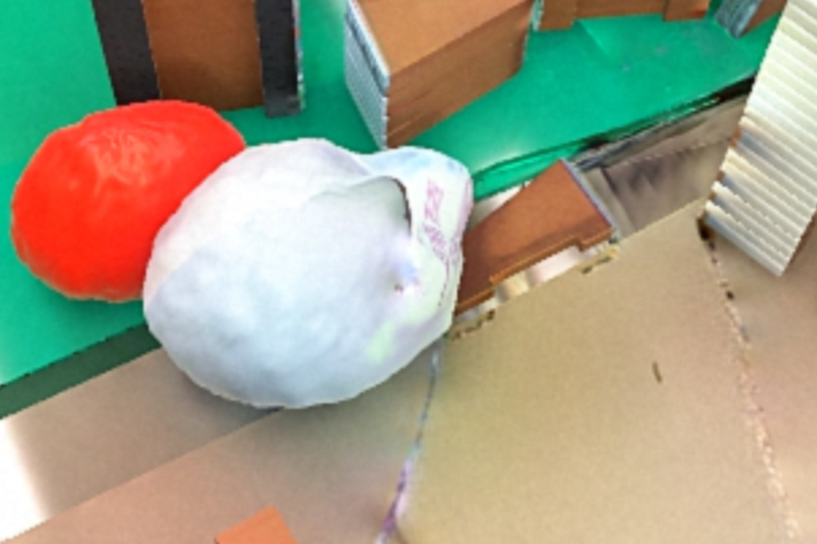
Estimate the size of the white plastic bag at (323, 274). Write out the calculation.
True size ≈ 22.3 cm
Edges: (151, 259), (456, 287)
Size in pixels = √((456 - 151)² + (287 - 259)²) = 306 px
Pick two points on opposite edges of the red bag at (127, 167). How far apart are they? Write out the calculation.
True size ≈ 17.5 cm
Edges: (48, 283), (174, 100)
Size in pixels = √((174 - 48)² + (283 - 100)²) = 222 px
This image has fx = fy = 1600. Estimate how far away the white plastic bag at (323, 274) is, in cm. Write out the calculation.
Depth = focal length × true size / size in pixels = 1600 × 22.3 / 306 = 116.6 cm
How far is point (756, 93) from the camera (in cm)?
115.9
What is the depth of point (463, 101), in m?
1.359
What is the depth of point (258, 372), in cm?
113.5
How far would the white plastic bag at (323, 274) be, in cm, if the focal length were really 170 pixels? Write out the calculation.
Depth = focal length × true size / size in pixels = 170 × 22.3 / 306 = 12.4 cm
